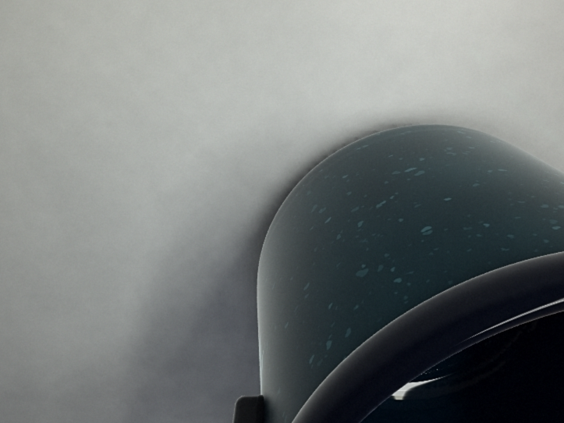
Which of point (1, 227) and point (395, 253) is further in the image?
point (1, 227)

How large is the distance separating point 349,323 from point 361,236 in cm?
2.2

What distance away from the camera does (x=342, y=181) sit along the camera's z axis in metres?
0.12

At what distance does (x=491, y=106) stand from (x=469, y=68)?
13 millimetres

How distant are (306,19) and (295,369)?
0.09 metres

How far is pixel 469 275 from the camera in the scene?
0.07m

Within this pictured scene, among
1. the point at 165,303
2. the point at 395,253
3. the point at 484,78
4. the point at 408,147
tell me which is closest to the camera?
the point at 395,253

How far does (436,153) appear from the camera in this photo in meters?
0.12

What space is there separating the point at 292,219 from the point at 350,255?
37mm

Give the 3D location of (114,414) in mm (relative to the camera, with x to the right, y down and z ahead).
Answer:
(-57, 70, 182)

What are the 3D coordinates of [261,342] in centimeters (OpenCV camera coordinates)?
(-0.5, 3.0, 12.0)

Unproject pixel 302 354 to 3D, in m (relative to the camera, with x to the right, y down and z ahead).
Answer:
(0.003, 0.024, 0.089)

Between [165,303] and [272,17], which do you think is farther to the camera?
[165,303]

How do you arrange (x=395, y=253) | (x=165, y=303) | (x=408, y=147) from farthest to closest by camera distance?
(x=165, y=303)
(x=408, y=147)
(x=395, y=253)

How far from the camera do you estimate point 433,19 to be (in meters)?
0.14

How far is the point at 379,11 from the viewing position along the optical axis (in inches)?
5.40

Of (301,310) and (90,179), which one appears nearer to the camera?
(301,310)

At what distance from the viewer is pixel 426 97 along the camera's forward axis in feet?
0.48

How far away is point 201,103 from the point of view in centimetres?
14.3

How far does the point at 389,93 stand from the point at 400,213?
2.34 inches

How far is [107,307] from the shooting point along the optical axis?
0.544 feet

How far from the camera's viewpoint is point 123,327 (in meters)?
0.17

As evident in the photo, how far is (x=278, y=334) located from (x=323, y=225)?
0.03 metres
